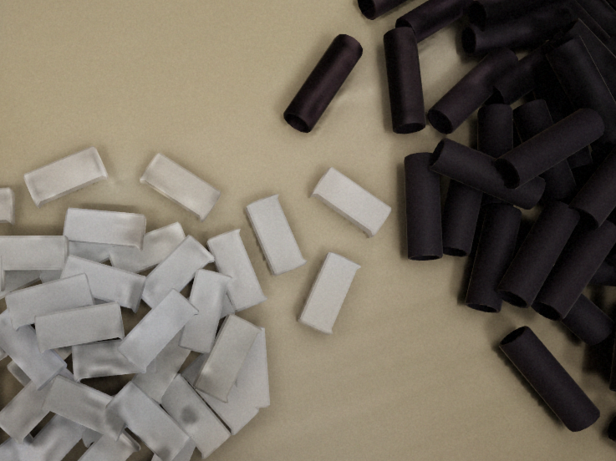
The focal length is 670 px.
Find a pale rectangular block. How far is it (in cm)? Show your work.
Location: (287, 255)
Edge pixels: (260, 198), (290, 270)
Span in the image = sqrt((290 - 260)^2 + (270 - 198)^2) = 78 px
Actual span ≈ 1.5 cm
Depth = focal length * actual span / span in the image = 670 * 1.5 / 78 = 12.9 cm
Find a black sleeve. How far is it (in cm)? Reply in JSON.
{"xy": [549, 372], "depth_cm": 12.4}
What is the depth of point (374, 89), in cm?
14.0
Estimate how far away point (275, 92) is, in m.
0.138
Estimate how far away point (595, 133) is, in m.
0.123
